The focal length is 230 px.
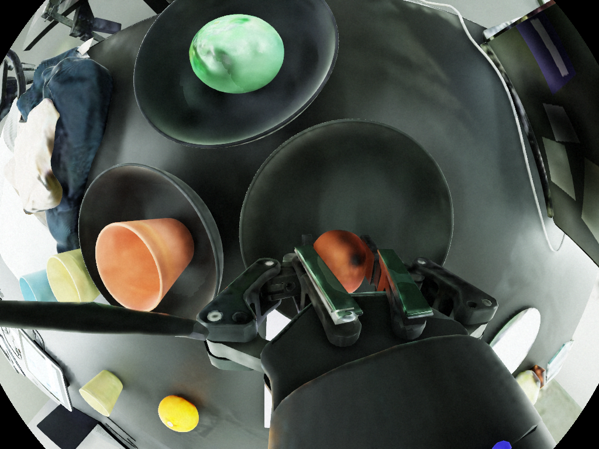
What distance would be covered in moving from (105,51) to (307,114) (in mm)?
312

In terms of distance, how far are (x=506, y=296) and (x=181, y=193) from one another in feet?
1.53

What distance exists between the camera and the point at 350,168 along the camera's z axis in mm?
210

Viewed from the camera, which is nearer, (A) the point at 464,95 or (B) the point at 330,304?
(B) the point at 330,304

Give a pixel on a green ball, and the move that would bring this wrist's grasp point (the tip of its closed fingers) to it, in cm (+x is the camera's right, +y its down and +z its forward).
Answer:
(220, 45), offset (-8.2, -13.9, -5.4)

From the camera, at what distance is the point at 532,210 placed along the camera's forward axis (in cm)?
22.2

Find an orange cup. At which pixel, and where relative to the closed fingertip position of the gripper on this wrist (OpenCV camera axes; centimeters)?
[156,256], offset (-13.0, 0.8, -3.0)

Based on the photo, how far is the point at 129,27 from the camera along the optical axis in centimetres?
17.3

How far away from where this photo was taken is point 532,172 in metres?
0.21

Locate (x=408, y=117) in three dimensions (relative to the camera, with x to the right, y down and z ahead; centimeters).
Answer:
(11.2, -10.9, 20.5)

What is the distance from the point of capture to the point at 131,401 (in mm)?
324

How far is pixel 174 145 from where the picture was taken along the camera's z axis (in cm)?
21.3

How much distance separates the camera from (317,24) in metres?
0.15

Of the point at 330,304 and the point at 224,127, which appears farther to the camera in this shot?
the point at 224,127

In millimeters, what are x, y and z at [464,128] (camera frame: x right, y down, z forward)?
(188, -110, 204)

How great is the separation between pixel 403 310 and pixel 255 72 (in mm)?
173

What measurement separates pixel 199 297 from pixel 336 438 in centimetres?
22.1

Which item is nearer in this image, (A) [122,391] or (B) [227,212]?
(B) [227,212]

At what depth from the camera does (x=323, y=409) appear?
0.116 ft
